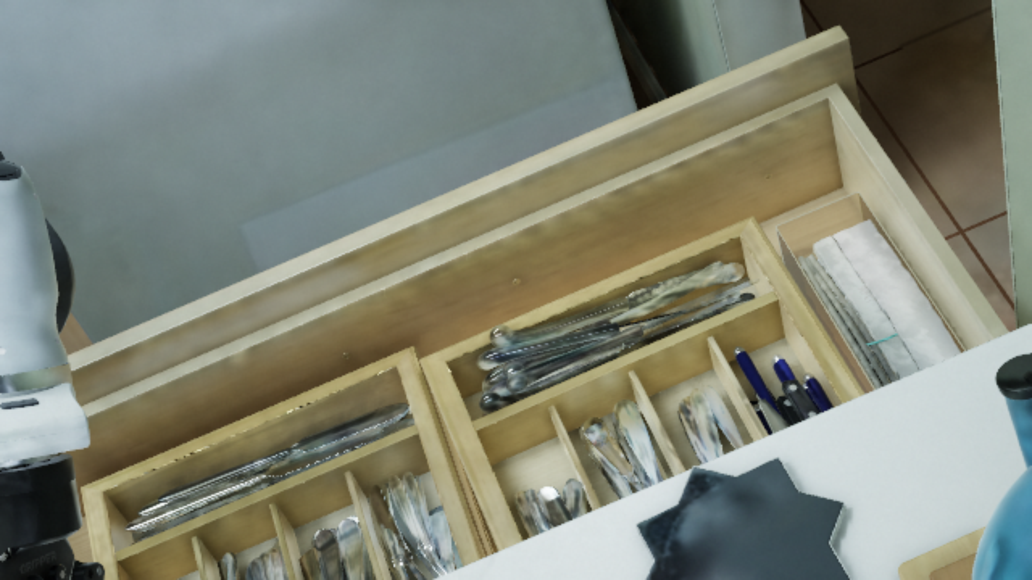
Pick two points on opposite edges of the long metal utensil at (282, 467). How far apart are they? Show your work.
True size: about 22.9 cm
Opposite edges: (124, 527), (383, 430)
Size in the image = sqrt((383 - 124)^2 + (527 - 430)^2) = 277 px
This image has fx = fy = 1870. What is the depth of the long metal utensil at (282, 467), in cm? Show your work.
Depth = focal length * true size / size in the image = 1870 * 22.9 / 277 = 154.6 cm
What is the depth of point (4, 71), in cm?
201.3
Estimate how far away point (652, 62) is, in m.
2.764
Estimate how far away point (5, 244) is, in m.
1.091
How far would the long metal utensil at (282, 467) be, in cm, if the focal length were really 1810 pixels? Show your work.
Depth = focal length * true size / size in the image = 1810 * 22.9 / 277 = 149.6 cm
